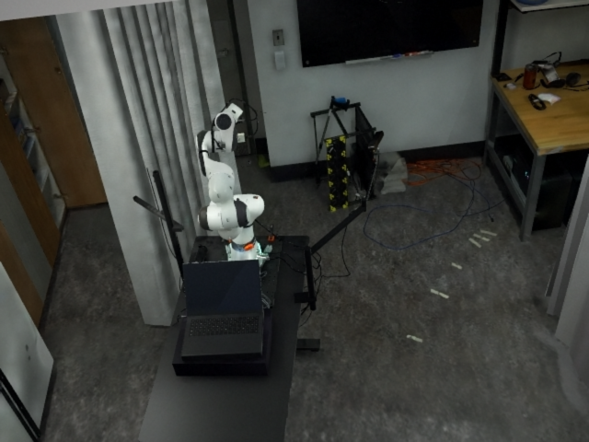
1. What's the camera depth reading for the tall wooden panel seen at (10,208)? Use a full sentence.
The tall wooden panel seen at (10,208) has a depth from the camera of 3.94 m.
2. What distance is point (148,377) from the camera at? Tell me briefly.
Point (148,377) has a depth from the camera of 3.95 m.
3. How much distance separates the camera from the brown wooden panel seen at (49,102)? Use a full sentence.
The estimated depth of the brown wooden panel seen at (49,102) from the camera is 4.40 m.
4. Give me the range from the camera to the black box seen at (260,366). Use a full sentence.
The z-distance from the camera to the black box seen at (260,366) is 2.81 m.
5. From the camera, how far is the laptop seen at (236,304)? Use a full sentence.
In this image, the depth of the laptop seen at (236,304) is roughly 2.94 m.
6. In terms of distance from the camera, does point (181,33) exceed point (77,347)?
No
